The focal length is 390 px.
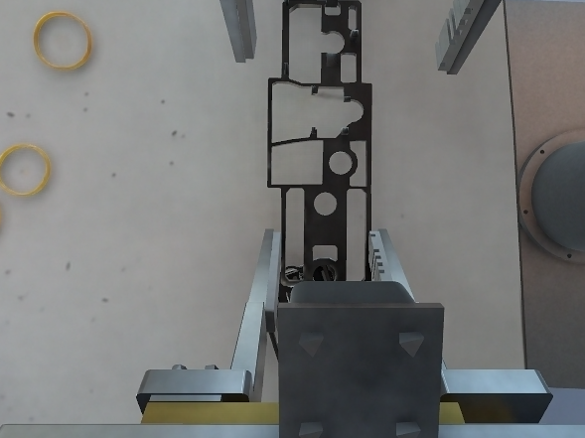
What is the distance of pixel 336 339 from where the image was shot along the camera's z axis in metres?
0.065

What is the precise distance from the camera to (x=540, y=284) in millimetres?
575

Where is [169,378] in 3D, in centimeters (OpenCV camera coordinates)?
(-2.9, 3.7, 9.5)

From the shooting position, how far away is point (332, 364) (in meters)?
0.066

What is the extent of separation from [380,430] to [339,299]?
0.023 meters

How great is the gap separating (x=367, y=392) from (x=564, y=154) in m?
0.583

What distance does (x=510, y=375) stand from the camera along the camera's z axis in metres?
0.093

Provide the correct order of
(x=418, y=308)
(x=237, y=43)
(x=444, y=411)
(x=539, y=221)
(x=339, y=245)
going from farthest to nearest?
(x=539, y=221) > (x=339, y=245) > (x=237, y=43) > (x=444, y=411) > (x=418, y=308)

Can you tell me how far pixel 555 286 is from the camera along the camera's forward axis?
0.575 metres

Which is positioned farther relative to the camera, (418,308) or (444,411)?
(444,411)

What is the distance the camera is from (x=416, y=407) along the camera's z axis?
67 mm

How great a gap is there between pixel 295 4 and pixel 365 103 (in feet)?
0.169

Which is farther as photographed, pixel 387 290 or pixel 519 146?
pixel 519 146

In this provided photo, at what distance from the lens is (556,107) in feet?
1.836

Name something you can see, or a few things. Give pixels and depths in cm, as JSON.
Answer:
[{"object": "yellow rubber band", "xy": [90, 40], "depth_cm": 21.4}]

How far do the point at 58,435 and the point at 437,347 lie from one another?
0.250 feet

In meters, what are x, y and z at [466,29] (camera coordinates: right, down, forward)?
(0.055, -0.059, 0.119)

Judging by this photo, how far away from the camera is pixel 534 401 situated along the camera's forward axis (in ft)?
0.300
